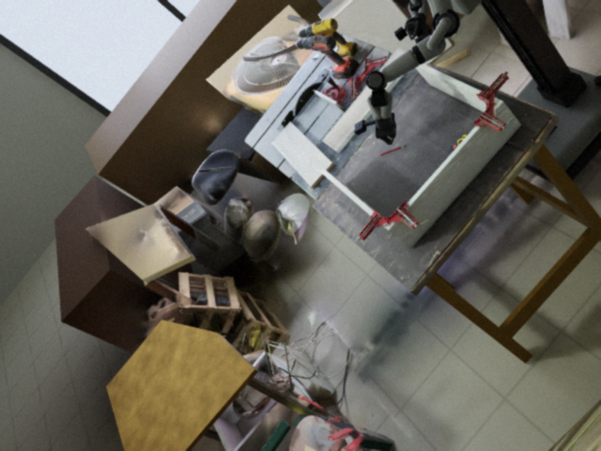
point (290, 86) minus the red corner clamp at (399, 216) depth: 1.09 metres
point (309, 43) depth (from camera): 2.77 metres
depth at the white board at (311, 162): 2.70 metres
